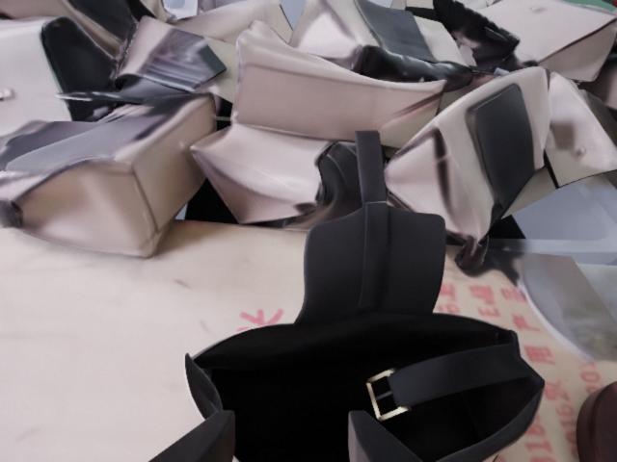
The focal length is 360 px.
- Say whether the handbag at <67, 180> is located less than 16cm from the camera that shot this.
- no
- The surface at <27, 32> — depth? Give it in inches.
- 20.8in
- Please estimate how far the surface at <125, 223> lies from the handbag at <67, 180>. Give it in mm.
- 68mm
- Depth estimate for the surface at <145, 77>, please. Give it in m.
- 0.559m
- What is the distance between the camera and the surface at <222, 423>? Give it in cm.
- 8.3cm
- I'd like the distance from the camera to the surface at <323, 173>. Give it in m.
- 0.423m
